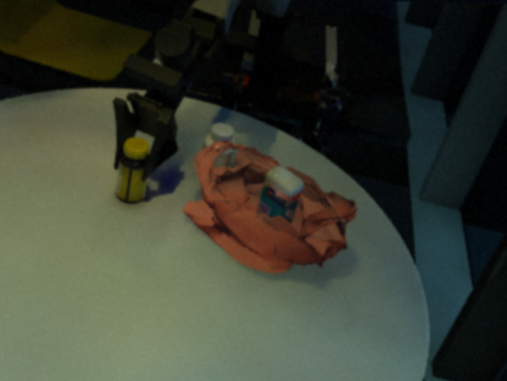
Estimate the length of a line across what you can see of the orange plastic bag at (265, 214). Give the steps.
Actual span ≈ 24.2 cm
Edges: (199, 180), (338, 252)
Span in pixels = √((338 - 199)² + (252 - 180)²) = 157 px
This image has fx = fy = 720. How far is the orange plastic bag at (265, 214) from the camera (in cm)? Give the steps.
Depth = focal length · actual span / span in pixels = 720 · 24.2 / 157 = 111.0 cm
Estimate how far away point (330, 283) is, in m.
1.138
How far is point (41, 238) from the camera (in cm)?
109.8
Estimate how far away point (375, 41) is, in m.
1.936
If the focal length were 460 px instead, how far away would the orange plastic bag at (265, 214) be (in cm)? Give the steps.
Depth = focal length · actual span / span in pixels = 460 · 24.2 / 157 = 70.9 cm
